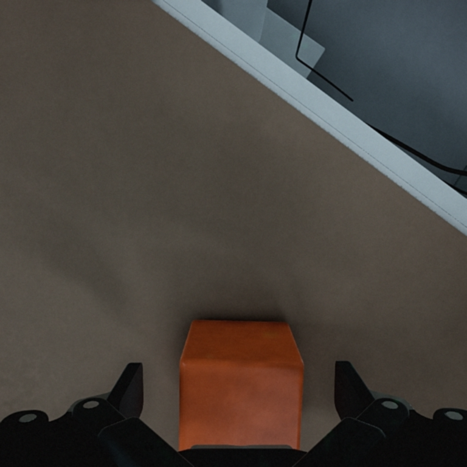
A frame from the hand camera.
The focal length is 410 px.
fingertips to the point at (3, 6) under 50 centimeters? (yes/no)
Yes.
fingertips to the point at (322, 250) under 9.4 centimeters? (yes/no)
Yes.
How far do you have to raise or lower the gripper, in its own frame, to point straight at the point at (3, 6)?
Up: 17.1 centimeters.
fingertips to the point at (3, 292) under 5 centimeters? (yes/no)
No.
